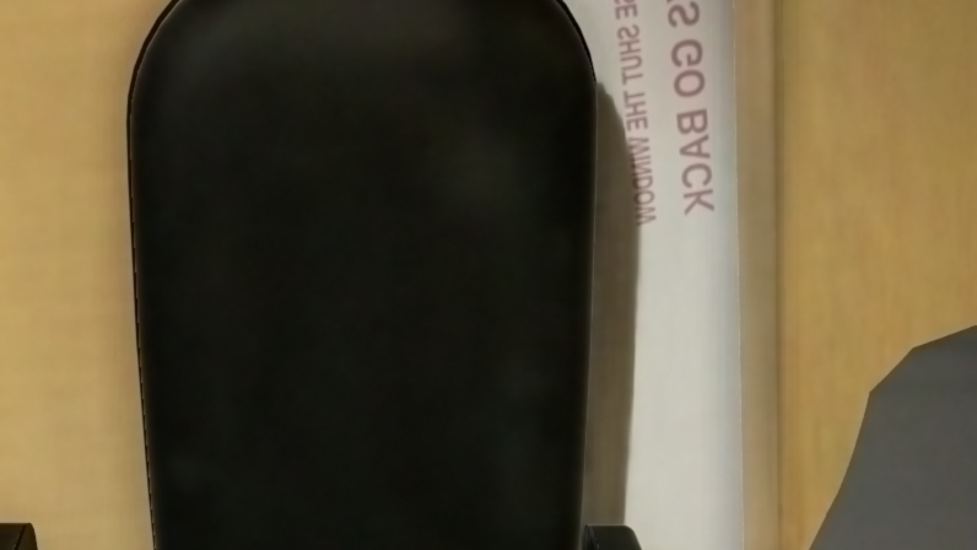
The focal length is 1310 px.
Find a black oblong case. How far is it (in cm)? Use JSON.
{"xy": [448, 187], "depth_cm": 17.2}
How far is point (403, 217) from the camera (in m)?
0.172
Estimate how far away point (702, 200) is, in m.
0.212
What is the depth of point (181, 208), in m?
0.172
